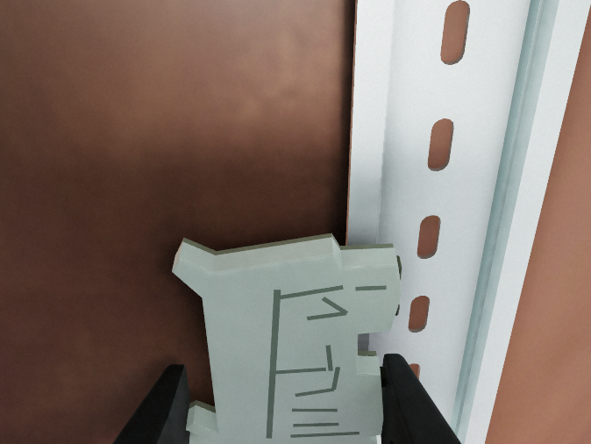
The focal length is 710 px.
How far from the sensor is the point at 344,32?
0.350ft

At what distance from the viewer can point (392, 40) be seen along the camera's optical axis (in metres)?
0.108

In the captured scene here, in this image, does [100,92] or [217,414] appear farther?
[217,414]

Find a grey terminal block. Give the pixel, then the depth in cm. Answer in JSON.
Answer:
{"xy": [302, 359], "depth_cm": 12.0}

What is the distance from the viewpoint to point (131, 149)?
0.111 metres

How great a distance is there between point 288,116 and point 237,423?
0.187 ft

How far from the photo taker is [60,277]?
123mm

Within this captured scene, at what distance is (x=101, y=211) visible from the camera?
0.384 feet

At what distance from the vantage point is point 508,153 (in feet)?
0.400

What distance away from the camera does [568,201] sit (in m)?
0.136

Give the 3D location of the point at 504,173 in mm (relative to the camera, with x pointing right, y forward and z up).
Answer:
(36, 124, 8)

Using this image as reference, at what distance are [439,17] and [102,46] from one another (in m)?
0.050

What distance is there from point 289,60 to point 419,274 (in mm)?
52

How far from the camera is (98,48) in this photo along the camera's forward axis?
101mm

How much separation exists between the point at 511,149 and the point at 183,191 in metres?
0.056

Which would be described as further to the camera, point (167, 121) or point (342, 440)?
point (342, 440)

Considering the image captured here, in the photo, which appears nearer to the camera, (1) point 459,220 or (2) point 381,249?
(2) point 381,249

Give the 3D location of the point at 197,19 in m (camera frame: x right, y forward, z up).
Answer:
(-0.014, 0.101, 0.029)
